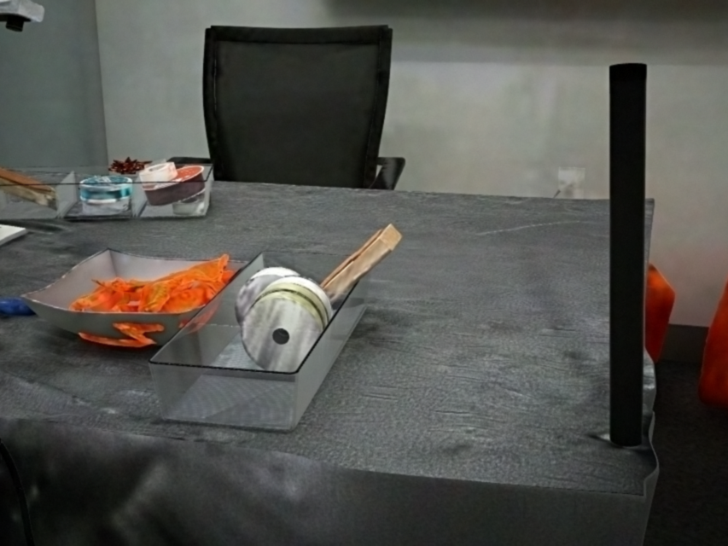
How much distance separates the camera from point [126, 4] (m)? 2.99
Please tell me the depth of point [497, 106] as seen from the camera. (in m) 2.80
Tell me which of point [61, 506] and point [398, 151] is more distant from the lens. point [398, 151]
What's the camera's distance to point [591, 158] (m)? 2.78
Point [497, 106] and point [224, 88]: distance (m)? 0.79
